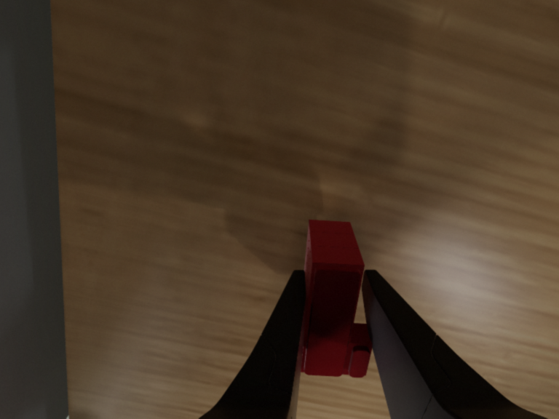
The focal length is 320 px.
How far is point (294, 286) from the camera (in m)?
0.109
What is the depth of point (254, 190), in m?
0.135
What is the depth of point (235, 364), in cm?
17.9
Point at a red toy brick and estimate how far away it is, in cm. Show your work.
Position in the image: (351, 356)
Endpoints: (335, 376), (341, 221)
Apparent size = √((341 - 335)² + (376 - 221)²) = 155 px
True size ≈ 5.5 cm
Distance = focal length · true size / apparent size = 320 · 5.5 / 155 = 11.4 cm
